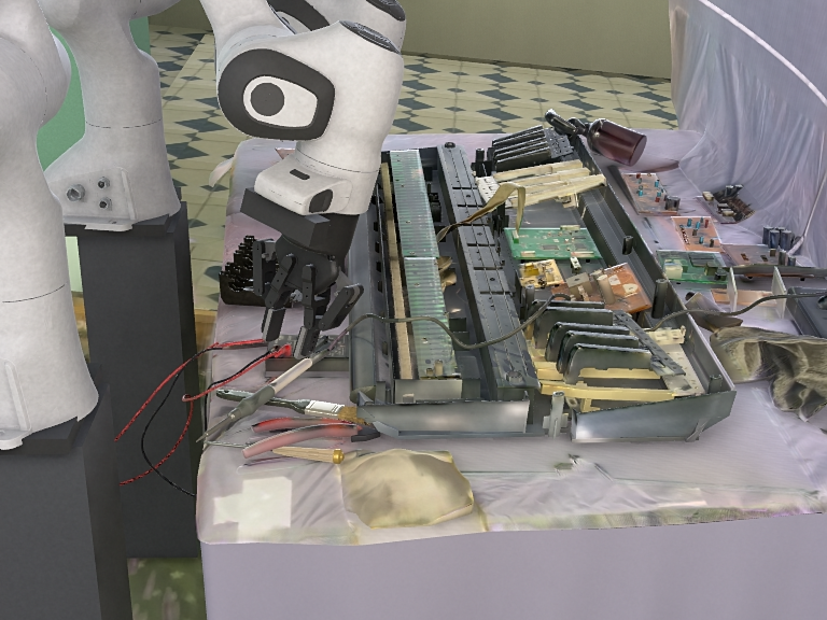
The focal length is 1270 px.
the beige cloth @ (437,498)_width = 0.12 m.
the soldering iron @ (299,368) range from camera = 1.38 m.
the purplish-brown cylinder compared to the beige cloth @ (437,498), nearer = The beige cloth.
